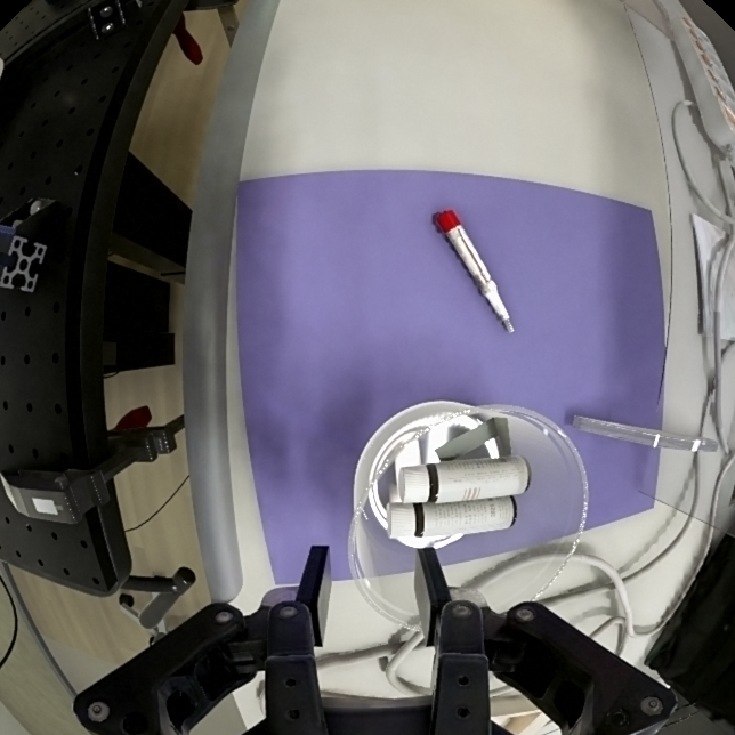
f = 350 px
Along the camera's viewing axis, the small bottle @ (476, 510) is 18.2 centimetres out.
In this image, the depth of the paper slip @ (482, 431) is roughly 19.0 centimetres.
Point (604, 466) appears at a camera distance of 21.5 centimetres.
In this image, point (413, 33) is behind point (49, 418) by roughly 3.8 centimetres.
